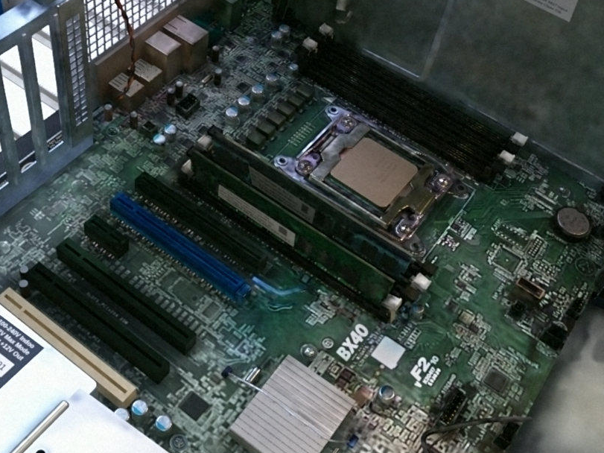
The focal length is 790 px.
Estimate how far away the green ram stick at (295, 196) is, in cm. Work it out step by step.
Actual size ≈ 13.1 cm
Opposite edges: (213, 144), (406, 268)
Size in pixels = sqrt((406 - 213)^2 + (268 - 144)^2) = 229 px
Depth = focal length * actual size / size in pixels = 790 * 13.1 / 229 = 45.2 cm
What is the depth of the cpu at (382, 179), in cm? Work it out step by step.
Actual size ≈ 4.9 cm
Opposite edges: (338, 153), (407, 194)
Size in pixels = sqrt((407 - 338)^2 + (194 - 153)^2) = 80 px
Depth = focal length * actual size / size in pixels = 790 * 4.9 / 80 = 48.4 cm
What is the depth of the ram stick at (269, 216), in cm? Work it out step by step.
Actual size ≈ 13.2 cm
Opposite edges: (190, 164), (387, 294)
Size in pixels = sqrt((387 - 190)^2 + (294 - 164)^2) = 236 px
Depth = focal length * actual size / size in pixels = 790 * 13.2 / 236 = 44.2 cm
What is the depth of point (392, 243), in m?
0.42
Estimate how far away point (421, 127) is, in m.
0.52
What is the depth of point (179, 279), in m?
0.43
